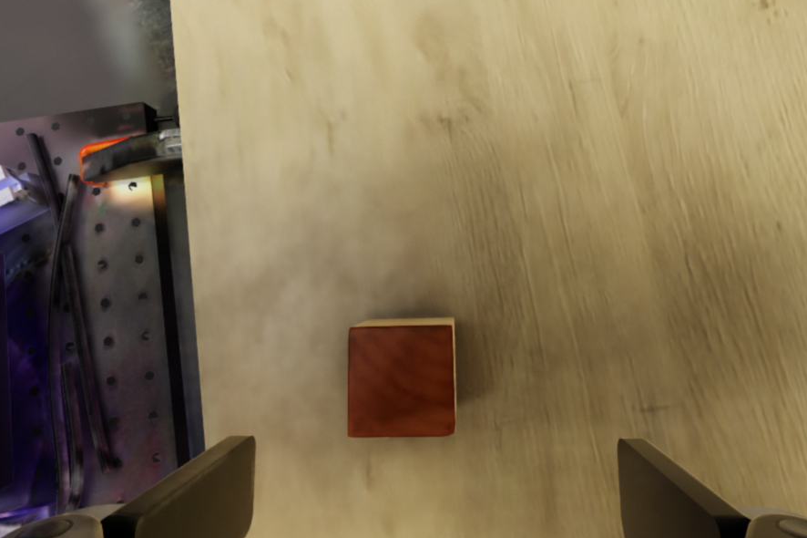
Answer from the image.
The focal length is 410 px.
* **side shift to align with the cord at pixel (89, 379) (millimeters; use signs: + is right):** -223
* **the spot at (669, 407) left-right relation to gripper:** right
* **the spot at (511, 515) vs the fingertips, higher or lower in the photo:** lower
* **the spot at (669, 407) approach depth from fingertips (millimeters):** 73
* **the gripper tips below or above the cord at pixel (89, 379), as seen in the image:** below
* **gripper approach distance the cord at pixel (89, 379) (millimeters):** 155
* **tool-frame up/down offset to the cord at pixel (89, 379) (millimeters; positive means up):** -12
